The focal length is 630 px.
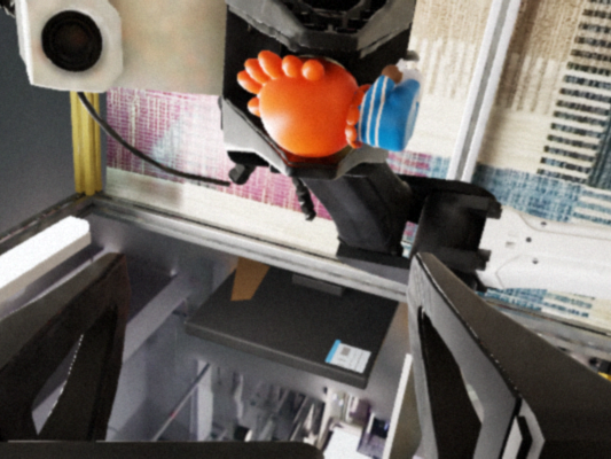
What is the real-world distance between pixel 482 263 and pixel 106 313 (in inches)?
16.33

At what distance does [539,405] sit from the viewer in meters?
0.09

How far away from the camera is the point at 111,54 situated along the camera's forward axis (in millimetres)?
223

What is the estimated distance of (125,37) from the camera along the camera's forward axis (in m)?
0.24

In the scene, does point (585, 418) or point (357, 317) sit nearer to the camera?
point (585, 418)

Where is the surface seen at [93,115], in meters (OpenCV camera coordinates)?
(-0.099, -0.053, 0.294)

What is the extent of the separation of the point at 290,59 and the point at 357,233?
39.0 cm

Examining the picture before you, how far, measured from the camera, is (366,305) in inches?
46.45

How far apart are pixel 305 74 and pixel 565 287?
0.42m

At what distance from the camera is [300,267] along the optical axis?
927 millimetres

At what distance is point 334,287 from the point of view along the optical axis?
1.19 metres

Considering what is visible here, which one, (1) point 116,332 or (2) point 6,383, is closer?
(2) point 6,383

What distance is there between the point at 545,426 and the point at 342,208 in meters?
0.43

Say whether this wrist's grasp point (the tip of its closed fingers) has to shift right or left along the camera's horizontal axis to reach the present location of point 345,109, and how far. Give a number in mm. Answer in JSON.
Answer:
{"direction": "right", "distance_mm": 20}

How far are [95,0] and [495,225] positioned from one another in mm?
399

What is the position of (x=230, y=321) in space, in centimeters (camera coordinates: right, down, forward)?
(-12.8, 15.9, 108.4)

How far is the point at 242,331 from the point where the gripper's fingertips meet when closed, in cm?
92.4

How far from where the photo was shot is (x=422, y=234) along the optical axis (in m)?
0.56

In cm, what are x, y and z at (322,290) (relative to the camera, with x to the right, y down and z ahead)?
(3.3, 11.7, 120.5)

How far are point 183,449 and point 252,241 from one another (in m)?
0.86

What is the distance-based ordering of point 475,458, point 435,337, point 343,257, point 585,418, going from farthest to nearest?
1. point 343,257
2. point 435,337
3. point 475,458
4. point 585,418

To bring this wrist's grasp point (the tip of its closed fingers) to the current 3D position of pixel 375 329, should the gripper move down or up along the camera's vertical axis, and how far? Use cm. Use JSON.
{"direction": "down", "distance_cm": 16.5}

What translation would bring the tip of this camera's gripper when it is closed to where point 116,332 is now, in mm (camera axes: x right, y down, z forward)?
(-35, 12, -9)

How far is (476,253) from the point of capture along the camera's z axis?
524 mm

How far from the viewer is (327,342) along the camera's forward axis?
1064 millimetres

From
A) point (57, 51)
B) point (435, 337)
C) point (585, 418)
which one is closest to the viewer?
point (585, 418)
